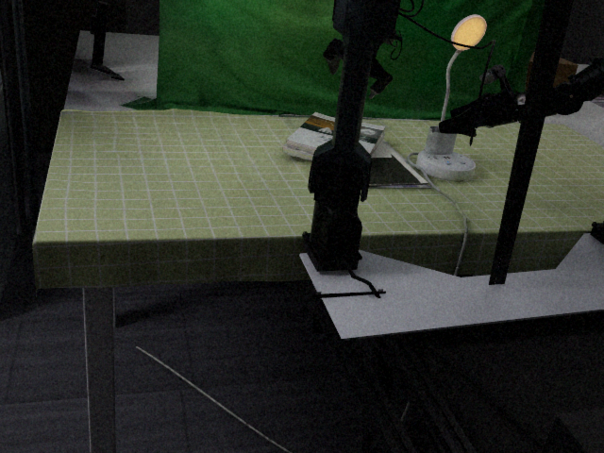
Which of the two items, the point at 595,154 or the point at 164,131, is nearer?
the point at 164,131

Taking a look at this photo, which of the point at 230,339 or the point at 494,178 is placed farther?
the point at 230,339

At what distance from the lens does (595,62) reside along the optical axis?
45.40 inches

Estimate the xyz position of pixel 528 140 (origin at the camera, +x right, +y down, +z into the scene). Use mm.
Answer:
(352, -134, 987)

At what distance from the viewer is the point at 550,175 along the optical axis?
1.564 m

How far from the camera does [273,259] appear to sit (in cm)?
113.3

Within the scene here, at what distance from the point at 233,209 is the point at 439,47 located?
905 millimetres

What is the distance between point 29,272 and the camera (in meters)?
2.243

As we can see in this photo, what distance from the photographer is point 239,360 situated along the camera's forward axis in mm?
1957

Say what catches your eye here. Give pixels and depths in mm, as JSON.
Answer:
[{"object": "white electrical appliance", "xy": [444, 166], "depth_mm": 1442}]

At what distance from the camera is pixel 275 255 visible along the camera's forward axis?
1.130 meters

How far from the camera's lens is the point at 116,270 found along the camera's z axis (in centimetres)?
106.3

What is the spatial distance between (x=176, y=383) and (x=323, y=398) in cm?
42.8

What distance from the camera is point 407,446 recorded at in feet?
2.434

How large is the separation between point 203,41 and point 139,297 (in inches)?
38.22

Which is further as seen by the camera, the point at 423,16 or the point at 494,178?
the point at 423,16

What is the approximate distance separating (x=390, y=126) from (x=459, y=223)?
561 mm

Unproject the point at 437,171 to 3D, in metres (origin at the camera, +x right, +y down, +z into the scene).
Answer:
(0.307, -0.125, 1.443)
